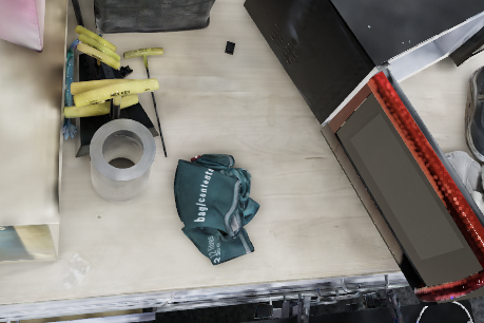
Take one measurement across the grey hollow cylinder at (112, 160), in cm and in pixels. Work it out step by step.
Actual size: about 9.6 cm
Edge pixels: (89, 160), (153, 160)
Apparent size = 153 - 89 = 64 px
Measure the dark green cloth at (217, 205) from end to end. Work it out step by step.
Actual size: about 19.6 cm
Edge pixels: (205, 154), (231, 259)
Apparent size = sqrt((231 - 205)^2 + (259 - 154)^2) = 108 px
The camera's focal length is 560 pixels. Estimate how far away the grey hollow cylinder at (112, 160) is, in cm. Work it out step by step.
Distance = focal length * actual size / apparent size = 560 * 9.6 / 64 = 84.0 cm
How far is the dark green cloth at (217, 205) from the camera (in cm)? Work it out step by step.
Distance = focal length * actual size / apparent size = 560 * 19.6 / 108 = 101.6 cm
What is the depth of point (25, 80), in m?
0.698
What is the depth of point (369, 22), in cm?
93.4
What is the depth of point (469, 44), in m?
1.220
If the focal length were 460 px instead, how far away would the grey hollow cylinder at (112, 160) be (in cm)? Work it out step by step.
Distance = focal length * actual size / apparent size = 460 * 9.6 / 64 = 69.0 cm
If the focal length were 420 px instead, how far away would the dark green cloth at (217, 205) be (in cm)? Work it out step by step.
Distance = focal length * actual size / apparent size = 420 * 19.6 / 108 = 76.2 cm
